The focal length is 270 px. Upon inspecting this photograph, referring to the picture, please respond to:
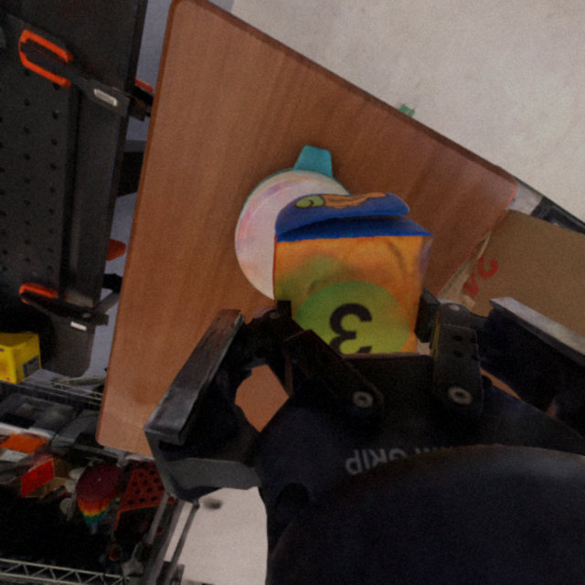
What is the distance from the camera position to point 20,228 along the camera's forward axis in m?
0.321

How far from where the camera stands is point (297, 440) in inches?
2.71

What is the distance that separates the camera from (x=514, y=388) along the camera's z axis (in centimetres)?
10.7

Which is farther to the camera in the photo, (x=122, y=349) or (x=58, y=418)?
(x=58, y=418)

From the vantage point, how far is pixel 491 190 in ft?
0.892

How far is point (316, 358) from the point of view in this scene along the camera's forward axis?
8.6cm

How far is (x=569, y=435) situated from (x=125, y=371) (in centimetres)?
44.1

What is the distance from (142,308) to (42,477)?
1.338m

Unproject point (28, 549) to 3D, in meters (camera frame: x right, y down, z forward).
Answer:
(-1.058, 1.032, 1.098)

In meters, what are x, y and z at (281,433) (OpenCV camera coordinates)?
(-0.003, 0.036, 0.070)

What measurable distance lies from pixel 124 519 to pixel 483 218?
165.3 cm

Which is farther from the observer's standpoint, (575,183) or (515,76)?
(575,183)

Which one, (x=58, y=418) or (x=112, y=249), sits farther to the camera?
(x=58, y=418)

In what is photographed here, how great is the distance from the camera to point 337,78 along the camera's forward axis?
23.2cm

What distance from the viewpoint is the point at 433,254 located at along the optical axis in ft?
0.994

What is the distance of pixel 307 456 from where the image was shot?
0.065m

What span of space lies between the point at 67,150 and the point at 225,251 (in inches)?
7.51
